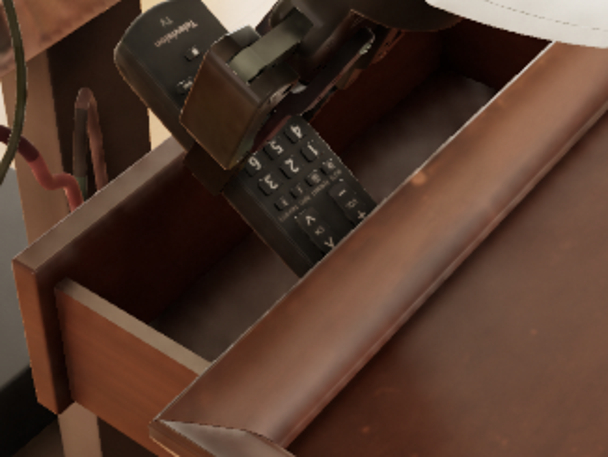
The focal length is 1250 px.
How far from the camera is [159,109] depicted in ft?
1.716

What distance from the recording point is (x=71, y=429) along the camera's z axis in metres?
0.982

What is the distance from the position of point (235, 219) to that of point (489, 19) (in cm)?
33.8

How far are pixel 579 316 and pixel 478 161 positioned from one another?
0.250 feet

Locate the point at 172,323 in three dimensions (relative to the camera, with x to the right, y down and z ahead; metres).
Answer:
(-0.068, 0.049, 0.647)

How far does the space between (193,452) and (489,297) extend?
149 mm

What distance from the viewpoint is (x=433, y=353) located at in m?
0.473

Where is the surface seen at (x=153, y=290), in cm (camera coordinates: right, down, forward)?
(-7.6, 3.1, 63.5)

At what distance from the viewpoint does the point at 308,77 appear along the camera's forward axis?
46.6 centimetres

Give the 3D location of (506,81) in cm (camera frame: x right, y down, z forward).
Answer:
(12.4, -9.1, 79.1)

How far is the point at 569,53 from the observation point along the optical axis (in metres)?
0.571

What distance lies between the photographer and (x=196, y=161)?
0.516 m

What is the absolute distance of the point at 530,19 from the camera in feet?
1.161

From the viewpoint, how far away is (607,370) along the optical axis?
0.469 meters

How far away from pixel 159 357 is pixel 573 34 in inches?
9.73

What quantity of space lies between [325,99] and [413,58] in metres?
0.256

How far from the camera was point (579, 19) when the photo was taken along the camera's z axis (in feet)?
1.170
